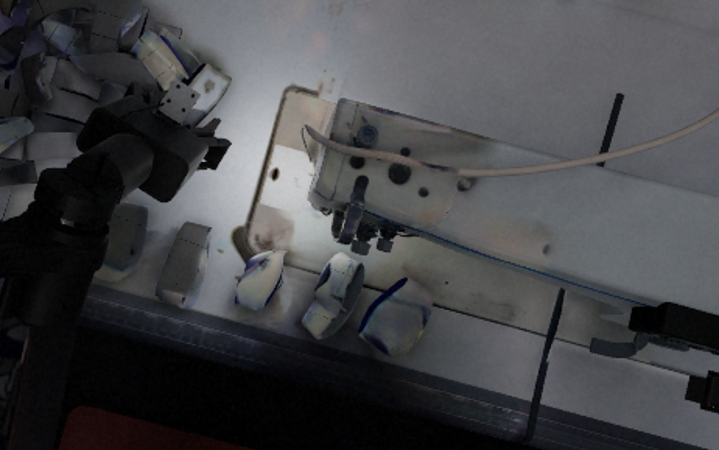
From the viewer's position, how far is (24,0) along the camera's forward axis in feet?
3.35

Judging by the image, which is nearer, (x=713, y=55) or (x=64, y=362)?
(x=713, y=55)

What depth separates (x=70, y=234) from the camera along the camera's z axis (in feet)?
2.10

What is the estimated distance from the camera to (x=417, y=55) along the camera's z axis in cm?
109.2

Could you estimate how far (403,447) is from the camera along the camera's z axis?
1.81m

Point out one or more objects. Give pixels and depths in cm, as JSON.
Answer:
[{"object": "grey strip", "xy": [59, 150], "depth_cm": 101.1}]

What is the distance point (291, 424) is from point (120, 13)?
986 mm

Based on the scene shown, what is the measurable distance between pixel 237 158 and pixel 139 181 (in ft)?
1.02

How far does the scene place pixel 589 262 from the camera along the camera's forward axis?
0.85 m

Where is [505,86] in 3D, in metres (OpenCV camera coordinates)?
(0.166, -0.159, 1.106)

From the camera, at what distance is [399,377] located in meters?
1.06

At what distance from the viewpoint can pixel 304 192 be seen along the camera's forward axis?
105.9cm

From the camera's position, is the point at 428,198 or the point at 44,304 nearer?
the point at 44,304

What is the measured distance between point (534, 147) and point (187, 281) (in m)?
0.42

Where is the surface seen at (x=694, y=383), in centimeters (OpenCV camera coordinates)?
(30.2, 14.3, 89.8)

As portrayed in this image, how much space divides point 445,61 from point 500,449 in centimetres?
97.1

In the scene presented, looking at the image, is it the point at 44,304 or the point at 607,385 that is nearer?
the point at 44,304

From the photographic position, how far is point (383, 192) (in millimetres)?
828
